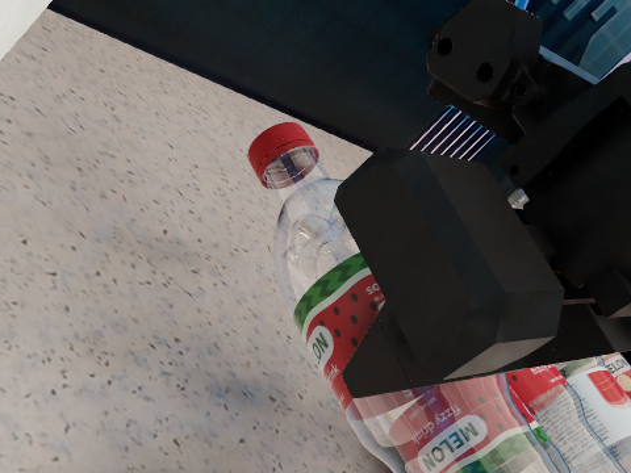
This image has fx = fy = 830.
Q: Is it point [546, 34] or point [210, 47] that's closer to the camera?
A: Point [210, 47]
Q: What's the range from the camera to point [426, 104]? Use centimeters.
A: About 79.7 cm
Q: What is the depth value of point [373, 185]? Use centimeters.
A: About 21.9 cm
Q: Work out how far point [15, 423] is from point [426, 104]. Use centimeters.
A: About 61.0 cm
Q: Work out how much farther point [329, 471] lies from the camera than point [103, 377] does. Use centimeters.
A: About 6.2 cm
Q: Where along the depth axis is point [15, 423], counting from the camera? Use centimeters.
A: About 25.0 cm
